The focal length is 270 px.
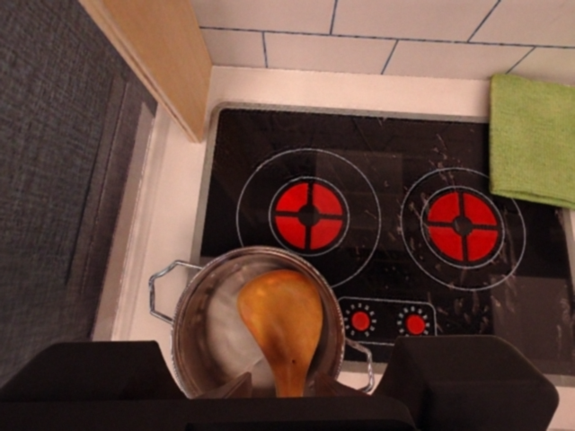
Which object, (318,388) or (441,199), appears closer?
(318,388)

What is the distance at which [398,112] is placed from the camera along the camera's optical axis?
0.216 metres

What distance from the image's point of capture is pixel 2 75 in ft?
0.587

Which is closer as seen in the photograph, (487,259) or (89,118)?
(487,259)

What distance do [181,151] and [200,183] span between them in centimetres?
3.4

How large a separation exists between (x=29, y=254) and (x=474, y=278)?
0.332 m

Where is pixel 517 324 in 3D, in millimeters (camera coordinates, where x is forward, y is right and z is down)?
(183, 158, 75)

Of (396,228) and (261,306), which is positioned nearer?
(261,306)

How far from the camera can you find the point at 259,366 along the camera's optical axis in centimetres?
17.7

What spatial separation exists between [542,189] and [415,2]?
6.26 inches

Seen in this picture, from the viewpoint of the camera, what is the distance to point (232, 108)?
0.713ft

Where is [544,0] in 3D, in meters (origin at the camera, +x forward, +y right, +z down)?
(0.161, 0.155, -0.130)

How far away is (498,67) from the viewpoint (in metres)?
0.213

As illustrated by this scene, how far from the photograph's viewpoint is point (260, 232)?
196 mm

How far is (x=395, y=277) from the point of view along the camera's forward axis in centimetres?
19.0

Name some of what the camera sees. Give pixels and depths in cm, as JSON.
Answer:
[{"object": "drumstick", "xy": [280, 303], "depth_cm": 15.1}]

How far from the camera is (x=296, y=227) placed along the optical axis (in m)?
0.197

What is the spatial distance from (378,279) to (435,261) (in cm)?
4.3
